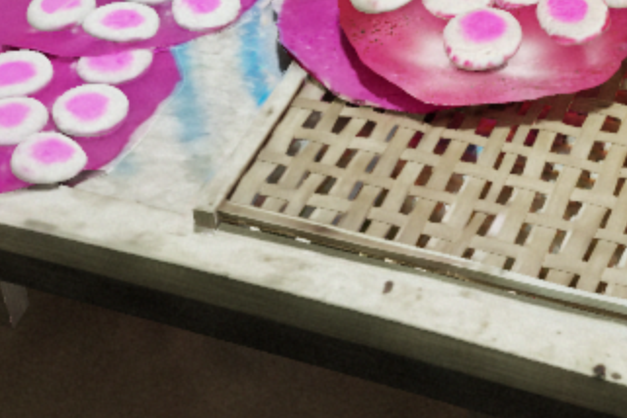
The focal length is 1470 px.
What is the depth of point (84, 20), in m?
1.75
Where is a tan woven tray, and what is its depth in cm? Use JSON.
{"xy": [295, 106], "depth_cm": 160.0}
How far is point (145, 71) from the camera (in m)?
1.68
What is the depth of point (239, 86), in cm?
165.9
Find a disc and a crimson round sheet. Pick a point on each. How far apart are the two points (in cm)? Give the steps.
Disc: at (24, 163), depth ≈ 154.4 cm
Crimson round sheet: at (420, 63), depth ≈ 159.1 cm
Difference across the image ≈ 43.3 cm
Depth difference = 159.1 − 154.4 = 4.7 cm
Straight-line distance = √(difference across the image² + depth difference²) = √(43.3² + 4.7²) = 43.6 cm
